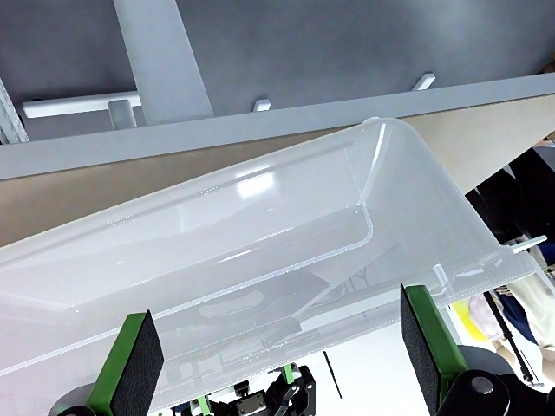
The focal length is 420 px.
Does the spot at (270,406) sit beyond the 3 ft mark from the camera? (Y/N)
N

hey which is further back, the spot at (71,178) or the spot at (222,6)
The spot at (222,6)

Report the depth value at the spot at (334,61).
5.4 ft

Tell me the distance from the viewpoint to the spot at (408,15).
5.1 ft

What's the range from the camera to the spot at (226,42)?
4.5 ft

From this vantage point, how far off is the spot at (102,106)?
4.6 ft

